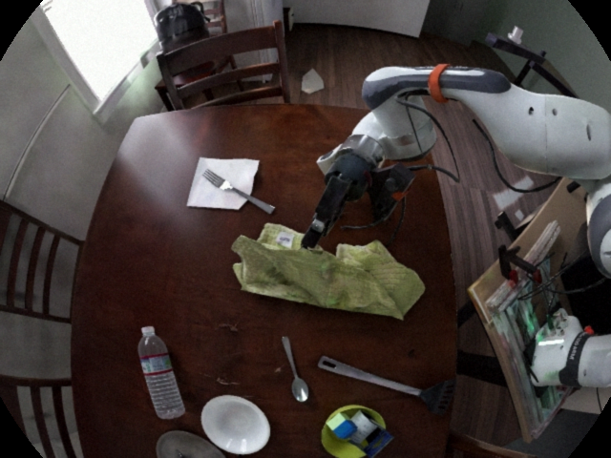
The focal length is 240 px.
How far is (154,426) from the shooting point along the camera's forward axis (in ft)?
1.105

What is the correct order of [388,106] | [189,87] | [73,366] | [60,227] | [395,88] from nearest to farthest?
[395,88] < [388,106] < [73,366] < [189,87] < [60,227]

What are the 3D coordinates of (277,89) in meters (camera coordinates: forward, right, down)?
(0.759, -0.101, -0.503)

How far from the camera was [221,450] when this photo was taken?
1.084 ft

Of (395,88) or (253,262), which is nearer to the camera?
(395,88)

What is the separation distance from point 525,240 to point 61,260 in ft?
6.125

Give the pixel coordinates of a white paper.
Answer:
(204, 191)

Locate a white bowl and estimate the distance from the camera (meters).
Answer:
(250, 431), 0.351 meters

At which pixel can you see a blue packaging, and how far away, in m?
[368,428], 0.313 m

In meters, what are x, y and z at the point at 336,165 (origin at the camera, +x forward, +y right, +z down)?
(0.391, 0.052, -0.106)

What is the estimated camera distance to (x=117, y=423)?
0.324 m

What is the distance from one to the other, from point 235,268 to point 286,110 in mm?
474

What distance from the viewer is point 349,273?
0.421 m

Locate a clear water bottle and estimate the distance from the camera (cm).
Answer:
(151, 363), 34.5 cm

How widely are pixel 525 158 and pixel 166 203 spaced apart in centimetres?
71.2

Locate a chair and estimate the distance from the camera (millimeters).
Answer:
[168,65], 550 millimeters

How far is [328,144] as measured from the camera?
1.946 ft

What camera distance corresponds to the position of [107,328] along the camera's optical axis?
1.365 ft

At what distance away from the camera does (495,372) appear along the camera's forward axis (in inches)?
16.58

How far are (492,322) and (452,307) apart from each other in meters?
0.123

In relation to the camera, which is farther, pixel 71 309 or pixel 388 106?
pixel 71 309

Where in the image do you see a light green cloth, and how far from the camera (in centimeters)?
(339, 287), 42.6 centimeters

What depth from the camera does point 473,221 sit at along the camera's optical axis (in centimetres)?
132.5
